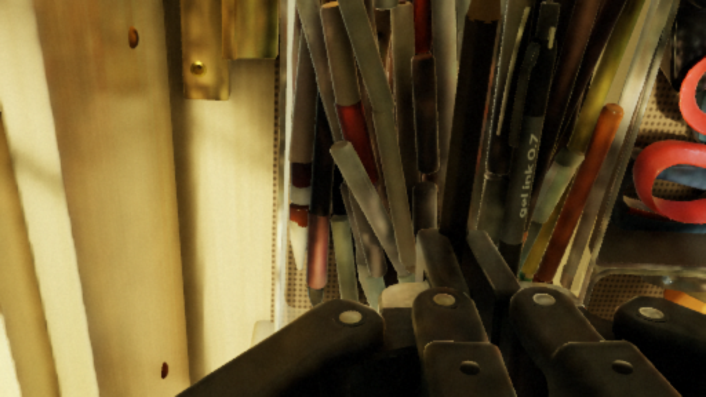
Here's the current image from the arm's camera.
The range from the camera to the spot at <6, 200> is 17.1 cm.
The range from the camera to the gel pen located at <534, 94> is 26.6 cm.
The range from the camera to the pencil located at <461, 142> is 14.6 cm.
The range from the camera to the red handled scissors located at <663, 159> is 28.4 cm.
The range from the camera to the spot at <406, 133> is 28.0 cm.
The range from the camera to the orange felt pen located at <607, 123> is 26.8 cm.
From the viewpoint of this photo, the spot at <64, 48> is 17.3 cm away.
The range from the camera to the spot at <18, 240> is 18.0 cm.
